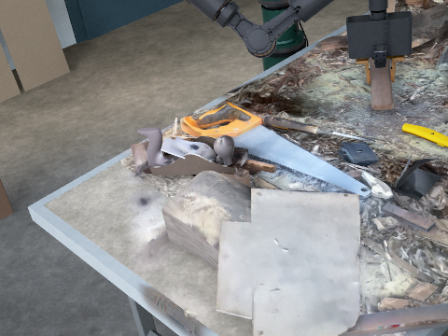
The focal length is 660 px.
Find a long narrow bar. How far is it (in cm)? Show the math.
Position in the image: (393, 322)
Endpoints: (418, 307), (421, 329)
Size in the image = √((421 - 418)² + (329 - 307)²) = 22 px
True size ≈ 3.3 cm
Distance = focal length × true size / size in the image = 660 × 3.3 / 22 = 99.0 cm
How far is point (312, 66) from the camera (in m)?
1.78
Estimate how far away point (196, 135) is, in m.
1.54
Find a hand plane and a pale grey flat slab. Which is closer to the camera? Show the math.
Hand plane: at (219, 157), depth ≈ 136.9 cm
Pale grey flat slab: at (293, 266), depth ≈ 108.2 cm
Compare the depths: 108.2 < 136.9
Answer: pale grey flat slab
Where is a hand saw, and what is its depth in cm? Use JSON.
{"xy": [251, 132], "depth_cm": 150.8}
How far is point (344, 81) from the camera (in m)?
1.67
